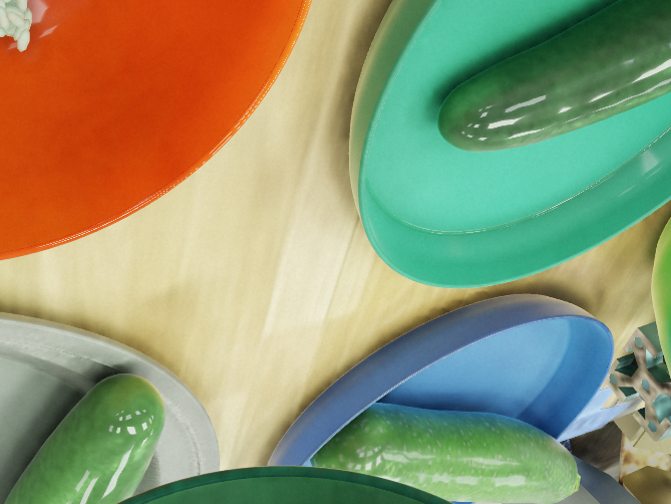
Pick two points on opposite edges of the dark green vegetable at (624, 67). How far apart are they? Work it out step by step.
Real size ≈ 3.0 cm
Edges: (597, 13), (642, 104)
Apparent size = sqrt((642 - 597)^2 + (104 - 13)^2) = 102 px
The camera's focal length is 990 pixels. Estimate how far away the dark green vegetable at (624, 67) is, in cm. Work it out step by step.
Distance = focal length * real size / apparent size = 990 * 3.0 / 102 = 29.1 cm
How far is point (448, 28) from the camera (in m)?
0.276
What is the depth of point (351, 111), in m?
0.289
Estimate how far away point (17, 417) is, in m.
0.321
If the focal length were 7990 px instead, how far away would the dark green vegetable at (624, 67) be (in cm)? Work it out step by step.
Distance = focal length * real size / apparent size = 7990 * 3.0 / 102 = 235.0 cm
